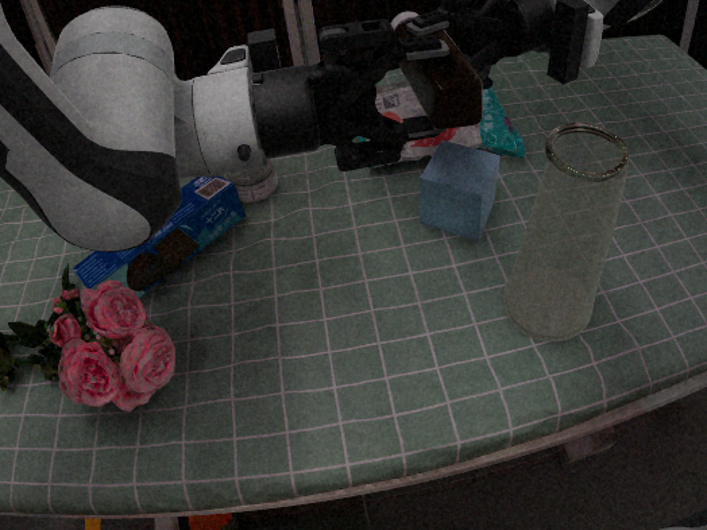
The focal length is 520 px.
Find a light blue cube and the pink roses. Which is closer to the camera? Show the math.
Light blue cube: at (445, 184), depth ≈ 54.7 cm
Pink roses: at (99, 360), depth ≈ 41.6 cm
Comparison: 41.6 < 54.7
Closer to the camera: pink roses
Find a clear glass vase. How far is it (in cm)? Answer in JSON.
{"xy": [559, 224], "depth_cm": 39.3}
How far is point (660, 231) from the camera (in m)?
0.555
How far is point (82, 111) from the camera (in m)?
0.288
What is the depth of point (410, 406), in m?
0.449
